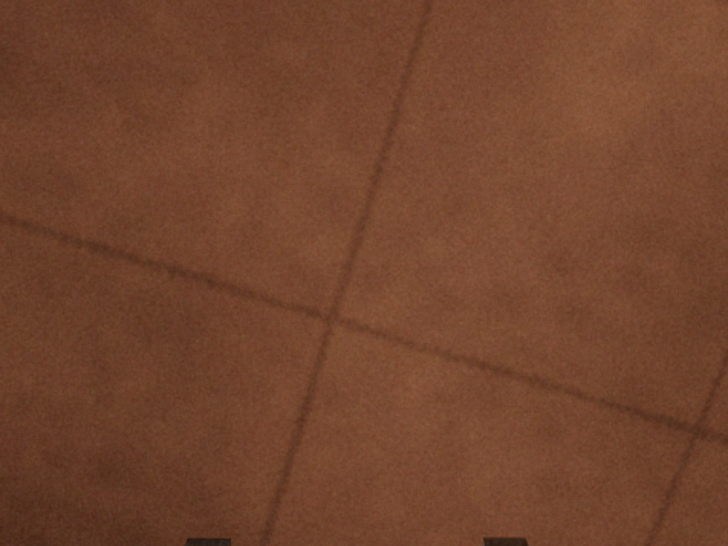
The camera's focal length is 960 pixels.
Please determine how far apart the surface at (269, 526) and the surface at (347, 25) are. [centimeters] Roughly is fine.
It comes to 51 centimeters.
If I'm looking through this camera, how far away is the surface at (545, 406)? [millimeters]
It's about 976 millimeters away.
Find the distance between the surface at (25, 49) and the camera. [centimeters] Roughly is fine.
Its depth is about 92 centimeters.
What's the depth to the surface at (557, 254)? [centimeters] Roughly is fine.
Maybe 95 centimeters.
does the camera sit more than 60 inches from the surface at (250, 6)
no
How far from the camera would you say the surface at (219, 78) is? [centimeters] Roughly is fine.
It's roughly 92 centimeters from the lens.
